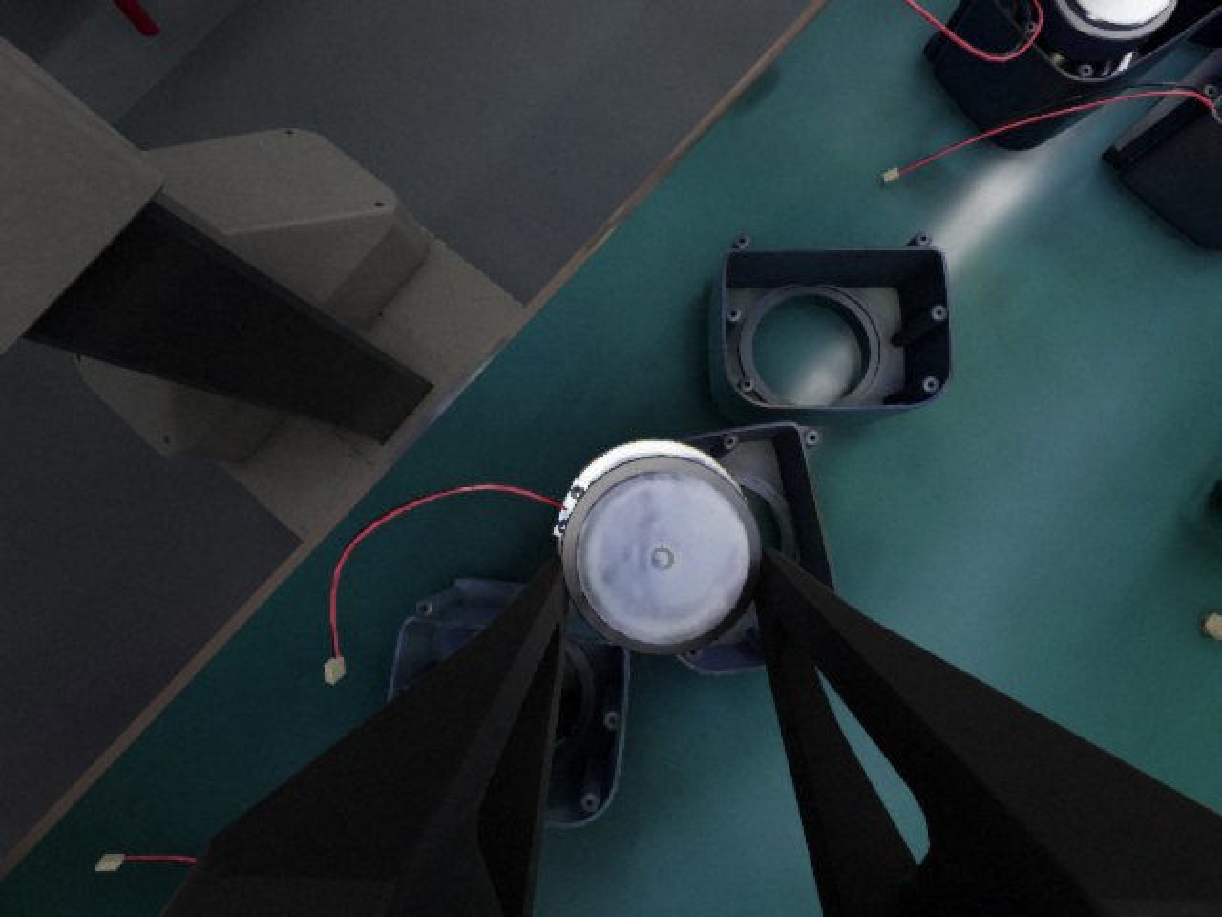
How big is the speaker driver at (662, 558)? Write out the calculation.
Real size ≈ 5.2 cm
Edge pixels: (627, 443), (690, 651)
Size in the image = √((690 − 627)² + (651 − 443)²) = 217 px
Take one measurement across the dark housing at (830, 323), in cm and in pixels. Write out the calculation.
Real size ≈ 6.4 cm
Edge pixels: (830, 246), (832, 425)
Size in the image = √((832 − 830)² + (425 − 246)²) = 179 px
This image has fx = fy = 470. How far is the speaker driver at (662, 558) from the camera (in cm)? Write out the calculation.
Depth = focal length × real size / size in the image = 470 × 5.2 / 217 = 11.3 cm
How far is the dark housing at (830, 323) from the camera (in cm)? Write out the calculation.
Depth = focal length × real size / size in the image = 470 × 6.4 / 179 = 16.8 cm
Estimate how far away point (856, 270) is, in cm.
18.1
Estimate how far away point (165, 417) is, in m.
0.608
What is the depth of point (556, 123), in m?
1.054
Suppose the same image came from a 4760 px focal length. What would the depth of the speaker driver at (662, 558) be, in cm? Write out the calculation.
Depth = focal length × real size / size in the image = 4760 × 5.2 / 217 = 114.1 cm
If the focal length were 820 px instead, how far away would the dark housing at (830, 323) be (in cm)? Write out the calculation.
Depth = focal length × real size / size in the image = 820 × 6.4 / 179 = 29.3 cm
